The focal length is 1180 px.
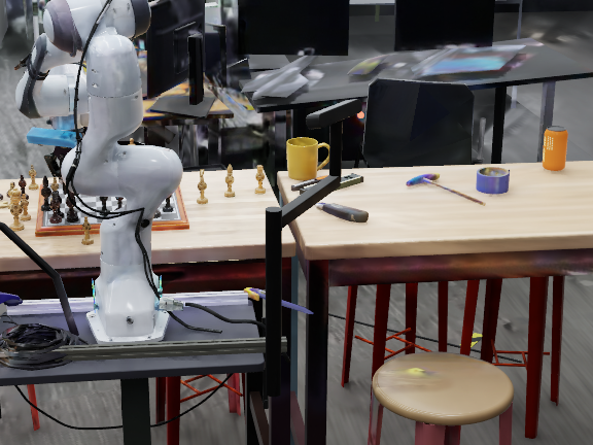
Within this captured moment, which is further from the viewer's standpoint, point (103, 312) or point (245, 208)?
point (245, 208)

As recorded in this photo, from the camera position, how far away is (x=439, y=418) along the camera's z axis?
2.67 meters

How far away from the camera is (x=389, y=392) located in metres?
2.77

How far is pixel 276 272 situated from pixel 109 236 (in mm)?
432

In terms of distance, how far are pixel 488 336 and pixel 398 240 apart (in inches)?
57.06

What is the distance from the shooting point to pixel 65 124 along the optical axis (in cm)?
281.6

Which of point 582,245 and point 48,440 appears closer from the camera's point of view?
point 582,245

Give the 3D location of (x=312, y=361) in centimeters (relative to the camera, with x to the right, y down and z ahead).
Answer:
(4.0, 34.6, 293.3)

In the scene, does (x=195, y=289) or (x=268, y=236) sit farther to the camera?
(x=195, y=289)

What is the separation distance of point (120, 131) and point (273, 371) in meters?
0.57

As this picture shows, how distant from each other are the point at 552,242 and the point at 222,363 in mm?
944

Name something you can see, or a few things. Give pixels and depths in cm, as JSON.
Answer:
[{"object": "orange soda can", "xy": [555, 159], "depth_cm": 335.7}, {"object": "stool", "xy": [426, 383], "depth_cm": 281.5}, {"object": "blue tape roll", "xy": [500, 177], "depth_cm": 316.5}]

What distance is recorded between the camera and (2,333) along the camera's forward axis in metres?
2.45

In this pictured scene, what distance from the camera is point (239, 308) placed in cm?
268.1

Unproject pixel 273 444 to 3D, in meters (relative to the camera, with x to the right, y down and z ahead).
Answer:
(-0.060, 0.572, 3.027)

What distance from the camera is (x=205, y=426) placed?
395.7 cm

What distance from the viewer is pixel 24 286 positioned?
2784mm

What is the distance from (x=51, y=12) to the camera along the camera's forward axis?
7.625 ft
